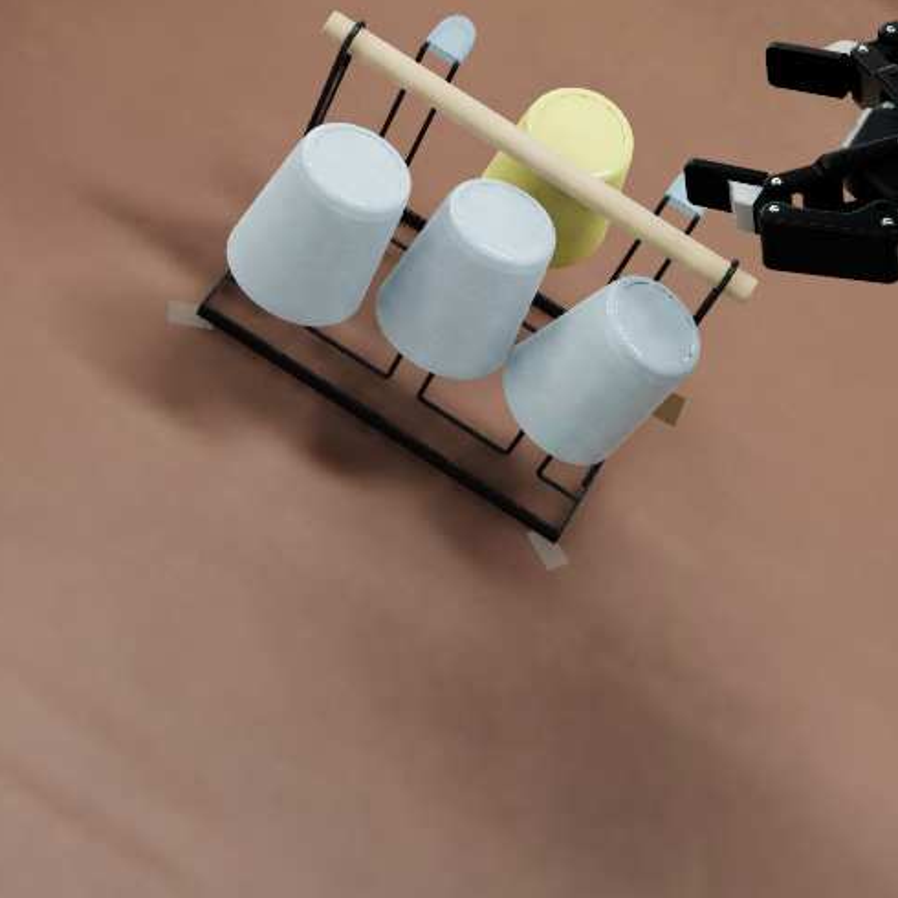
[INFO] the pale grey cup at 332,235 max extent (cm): 10.1
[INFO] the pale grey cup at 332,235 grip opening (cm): 6.6
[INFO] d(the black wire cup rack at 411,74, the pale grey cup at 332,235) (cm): 9.4
